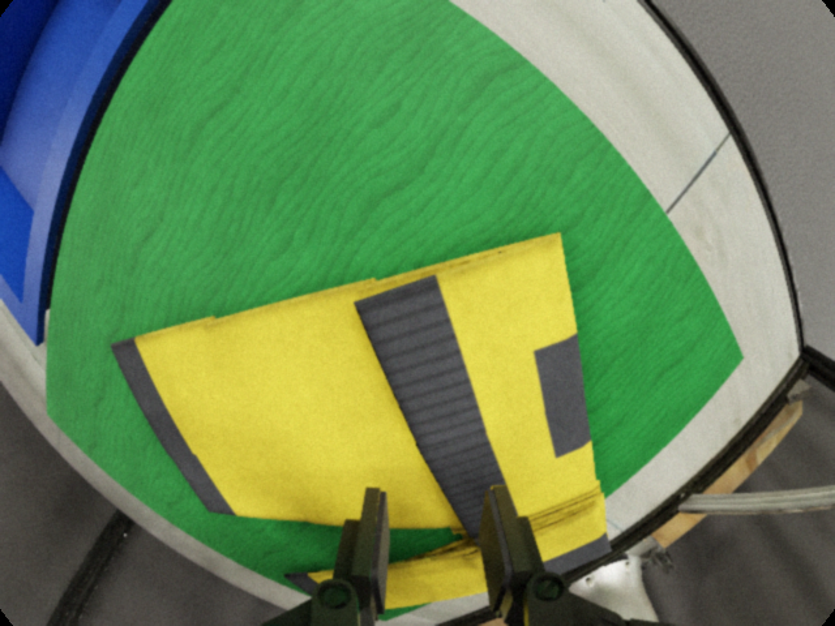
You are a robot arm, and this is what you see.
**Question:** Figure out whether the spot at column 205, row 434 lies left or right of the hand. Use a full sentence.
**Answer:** Relative to my fingers, the spot at column 205, row 434 is on my left.

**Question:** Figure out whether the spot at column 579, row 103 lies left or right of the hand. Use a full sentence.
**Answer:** Relative to my fingers, the spot at column 579, row 103 is on my right.

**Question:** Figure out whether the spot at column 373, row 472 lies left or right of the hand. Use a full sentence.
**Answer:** Relative to my fingers, the spot at column 373, row 472 is on my left.

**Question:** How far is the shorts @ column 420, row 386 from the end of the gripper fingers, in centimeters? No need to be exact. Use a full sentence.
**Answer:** The straight-line distance between the gripper tips and the shorts @ column 420, row 386 is 5 centimeters.

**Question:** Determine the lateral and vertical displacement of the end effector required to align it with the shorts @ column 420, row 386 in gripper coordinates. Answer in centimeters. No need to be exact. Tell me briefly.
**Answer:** It's 1 centimeter to the left and 4 centimeters up.

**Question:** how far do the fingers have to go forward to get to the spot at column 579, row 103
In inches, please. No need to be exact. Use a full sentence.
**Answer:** The approach-axis offset between the TCP and the spot at column 579, row 103 is 4 inches.

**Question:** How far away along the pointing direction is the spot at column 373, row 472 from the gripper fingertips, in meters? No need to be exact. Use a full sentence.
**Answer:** Ignoring sideways offset, the spot at column 373, row 472 is ahead of the fingertips along the gripper's axis by 0.04 meters.

